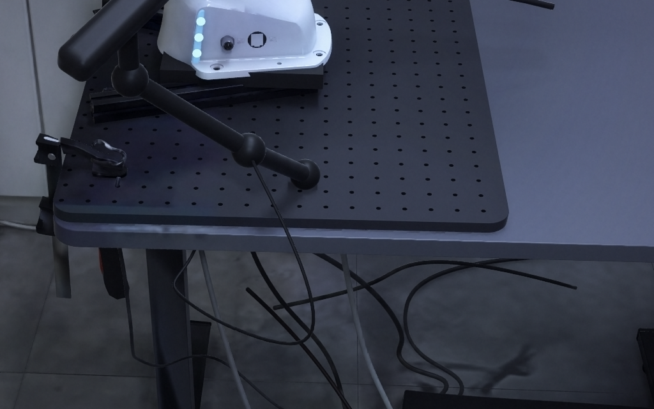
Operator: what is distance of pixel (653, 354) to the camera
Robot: 233 cm
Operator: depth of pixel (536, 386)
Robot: 234 cm
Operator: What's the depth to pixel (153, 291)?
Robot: 194 cm
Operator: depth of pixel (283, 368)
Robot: 236 cm
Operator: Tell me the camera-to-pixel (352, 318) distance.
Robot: 247 cm
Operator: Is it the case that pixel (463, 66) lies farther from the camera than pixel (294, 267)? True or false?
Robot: false
